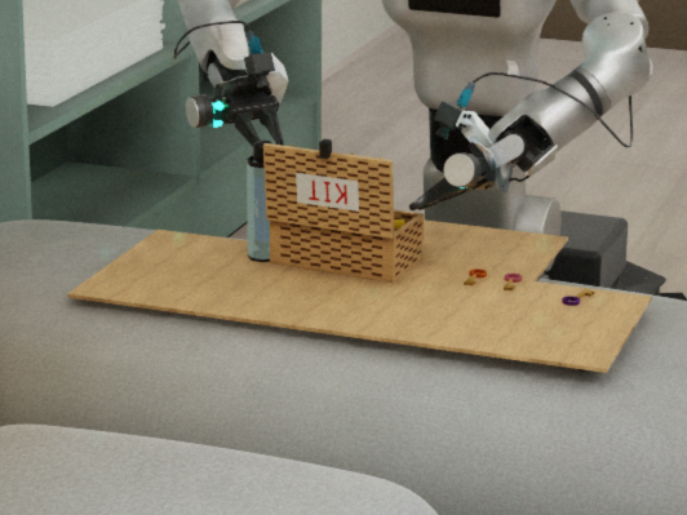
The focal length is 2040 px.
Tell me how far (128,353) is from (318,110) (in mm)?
1935

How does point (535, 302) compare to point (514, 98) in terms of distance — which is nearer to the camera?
point (535, 302)

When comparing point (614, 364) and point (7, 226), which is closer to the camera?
point (614, 364)

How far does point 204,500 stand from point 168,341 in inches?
16.63

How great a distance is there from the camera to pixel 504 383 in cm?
231.3

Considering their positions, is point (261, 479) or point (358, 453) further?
point (358, 453)

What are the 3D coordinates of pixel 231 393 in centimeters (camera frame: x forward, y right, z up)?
(233.5, -12.8, -15.5)

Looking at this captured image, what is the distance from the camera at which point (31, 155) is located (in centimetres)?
364.0

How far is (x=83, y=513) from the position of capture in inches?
78.27

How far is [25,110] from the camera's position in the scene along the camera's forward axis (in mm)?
3038

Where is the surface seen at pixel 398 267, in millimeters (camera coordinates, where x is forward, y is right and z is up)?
(2550, 68, -13)

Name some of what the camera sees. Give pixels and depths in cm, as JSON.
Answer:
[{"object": "hamper", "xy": [351, 229], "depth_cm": 253.3}, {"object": "wooden board", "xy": [203, 278], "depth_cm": 255.3}]

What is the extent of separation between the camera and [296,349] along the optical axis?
2.388 meters

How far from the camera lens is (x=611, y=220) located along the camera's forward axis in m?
3.284

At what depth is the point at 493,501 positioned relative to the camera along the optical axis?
221.6 cm

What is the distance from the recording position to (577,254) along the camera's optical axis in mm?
3140

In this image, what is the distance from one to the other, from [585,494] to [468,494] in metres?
0.129

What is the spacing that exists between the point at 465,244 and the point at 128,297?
472 mm
